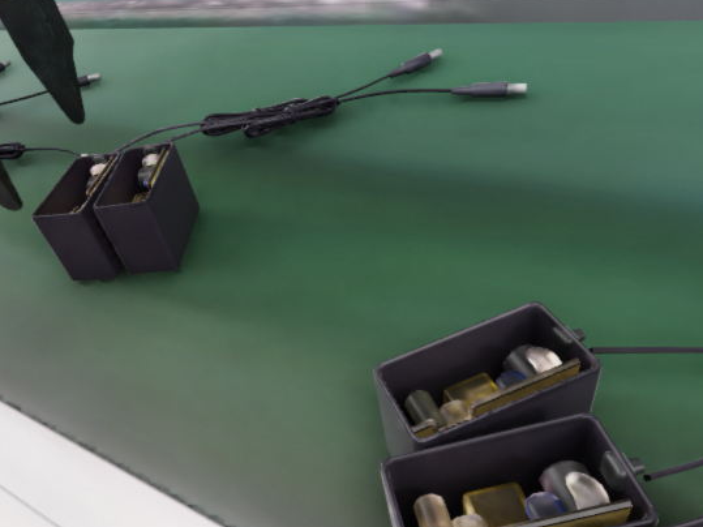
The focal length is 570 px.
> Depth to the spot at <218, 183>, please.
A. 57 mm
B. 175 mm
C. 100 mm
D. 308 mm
D
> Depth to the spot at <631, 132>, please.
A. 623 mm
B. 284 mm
B
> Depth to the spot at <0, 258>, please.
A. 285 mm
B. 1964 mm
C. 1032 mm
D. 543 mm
A
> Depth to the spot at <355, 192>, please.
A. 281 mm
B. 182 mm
A
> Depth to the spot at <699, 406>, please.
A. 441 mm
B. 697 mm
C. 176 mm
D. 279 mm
C
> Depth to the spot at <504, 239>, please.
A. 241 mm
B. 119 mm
A
